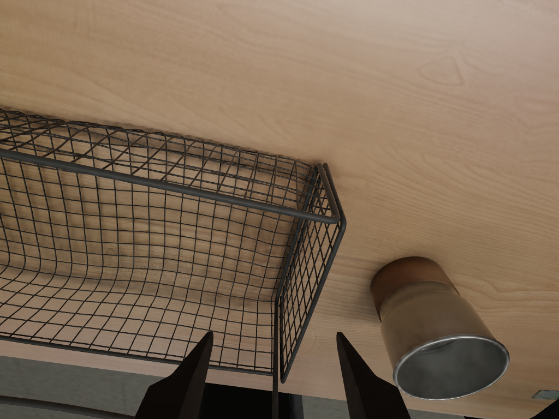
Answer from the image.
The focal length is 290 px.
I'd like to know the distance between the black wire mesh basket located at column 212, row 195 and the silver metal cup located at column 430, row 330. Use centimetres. About 16.9 cm.
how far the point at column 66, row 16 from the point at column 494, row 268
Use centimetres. About 37.0 cm.
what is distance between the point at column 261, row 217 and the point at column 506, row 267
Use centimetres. About 22.4 cm.
